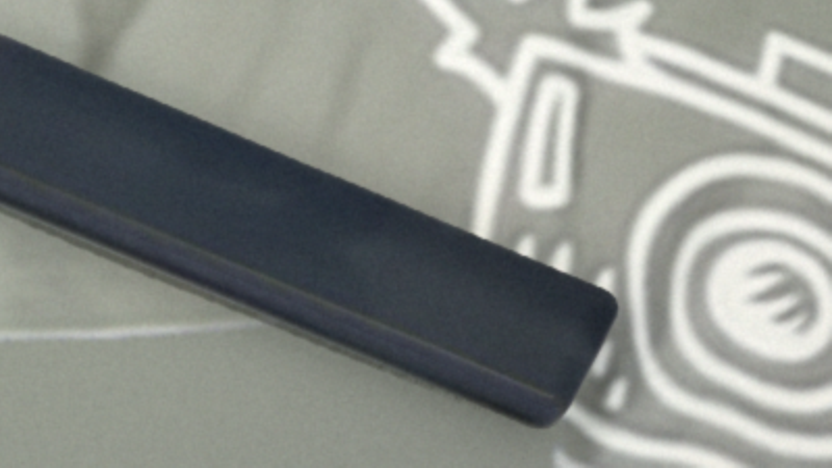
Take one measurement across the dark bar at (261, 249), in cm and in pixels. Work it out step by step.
Real span ~ 3.7 cm
Opposite edges: (238, 305), (299, 161)
Span in pixels = sqrt((299 - 238)**2 + (305 - 161)**2) = 156 px
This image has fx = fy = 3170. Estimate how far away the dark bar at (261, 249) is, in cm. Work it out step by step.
Depth = focal length * real span / span in pixels = 3170 * 3.7 / 156 = 75.2 cm
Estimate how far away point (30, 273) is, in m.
0.75
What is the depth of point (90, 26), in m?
0.77
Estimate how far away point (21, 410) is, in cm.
73.6
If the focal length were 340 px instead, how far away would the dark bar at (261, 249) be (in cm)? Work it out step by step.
Depth = focal length * real span / span in pixels = 340 * 3.7 / 156 = 8.1 cm
